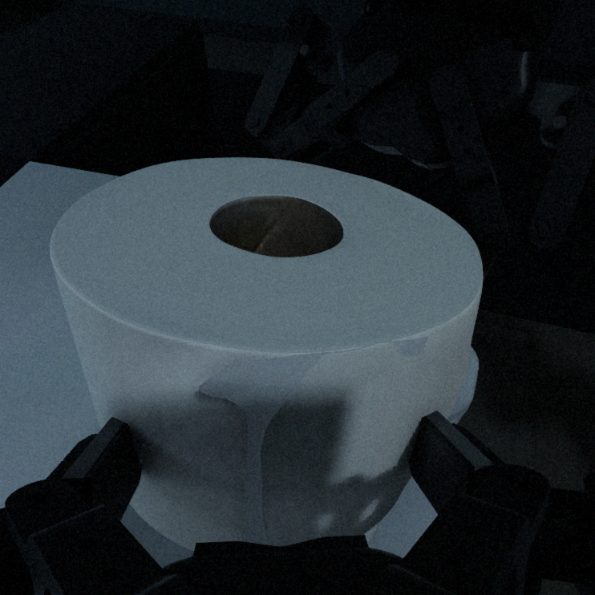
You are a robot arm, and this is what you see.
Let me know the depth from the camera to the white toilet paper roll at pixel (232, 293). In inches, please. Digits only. 4.7
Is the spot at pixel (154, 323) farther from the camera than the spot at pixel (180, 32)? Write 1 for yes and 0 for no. 0
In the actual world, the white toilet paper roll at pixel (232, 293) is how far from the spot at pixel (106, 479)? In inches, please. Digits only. 2.2
